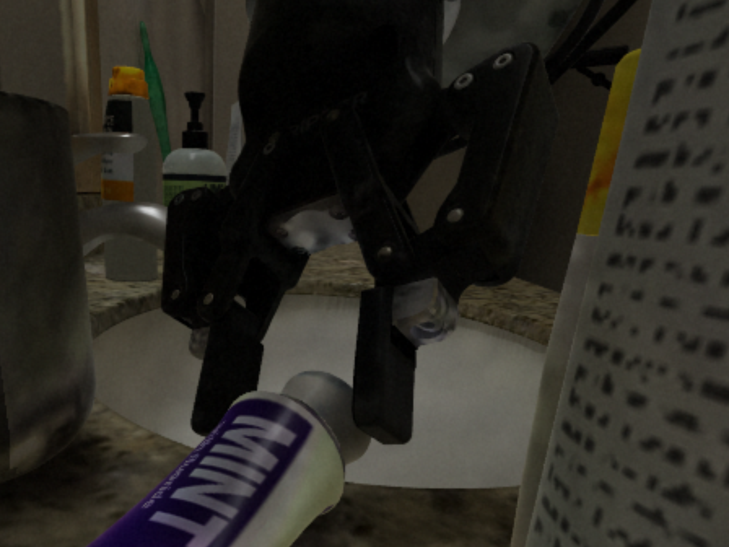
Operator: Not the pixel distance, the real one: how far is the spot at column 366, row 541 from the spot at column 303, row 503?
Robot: Around 4.0 centimeters.
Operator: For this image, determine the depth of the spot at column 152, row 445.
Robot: Its depth is about 17.3 centimeters.
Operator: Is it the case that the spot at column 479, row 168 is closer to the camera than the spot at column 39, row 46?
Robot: Yes
